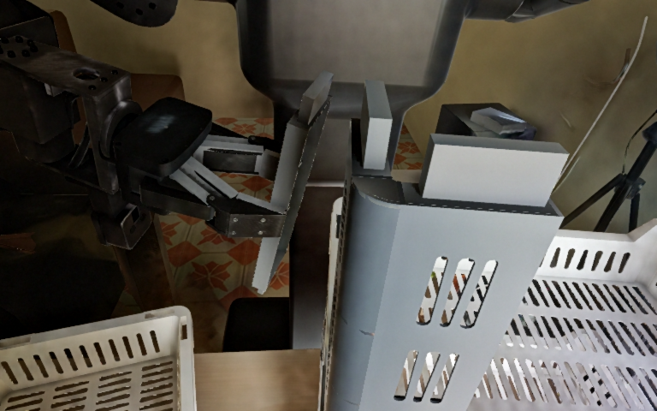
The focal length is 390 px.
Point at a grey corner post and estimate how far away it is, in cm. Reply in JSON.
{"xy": [495, 196], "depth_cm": 12.3}
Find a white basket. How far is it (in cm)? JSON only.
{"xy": [182, 360], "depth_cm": 51.8}
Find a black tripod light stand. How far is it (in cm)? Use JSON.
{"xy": [630, 184], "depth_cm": 88.6}
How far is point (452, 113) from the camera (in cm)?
152.6
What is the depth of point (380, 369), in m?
0.17
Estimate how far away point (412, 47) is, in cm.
43.5
